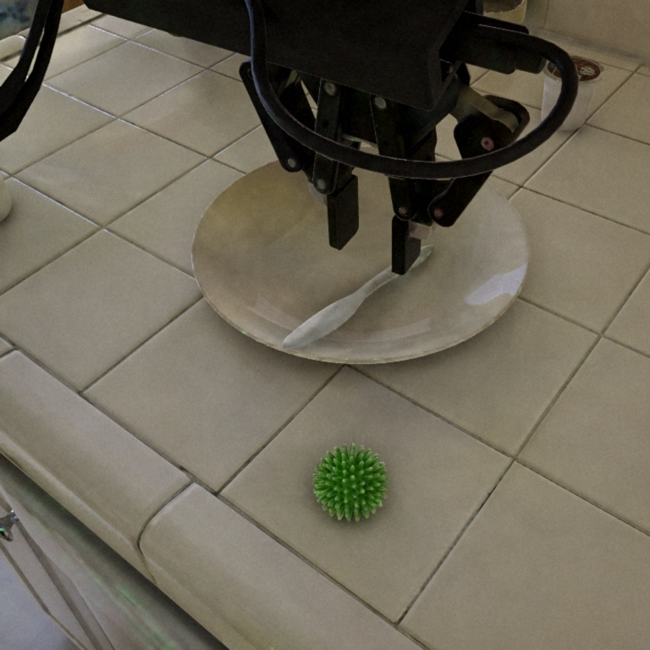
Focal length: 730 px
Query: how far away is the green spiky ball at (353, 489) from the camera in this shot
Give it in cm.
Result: 34.7 cm.
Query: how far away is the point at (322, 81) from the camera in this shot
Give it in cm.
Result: 31.5 cm.
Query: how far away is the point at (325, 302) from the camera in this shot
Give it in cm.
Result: 46.5 cm.
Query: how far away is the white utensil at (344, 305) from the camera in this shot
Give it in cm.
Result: 43.5 cm.
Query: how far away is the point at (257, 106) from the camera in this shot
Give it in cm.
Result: 35.3 cm.
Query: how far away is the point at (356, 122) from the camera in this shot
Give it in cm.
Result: 32.8 cm.
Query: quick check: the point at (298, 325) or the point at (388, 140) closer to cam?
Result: The point at (388, 140).
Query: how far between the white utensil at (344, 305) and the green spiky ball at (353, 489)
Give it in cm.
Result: 12.6 cm.
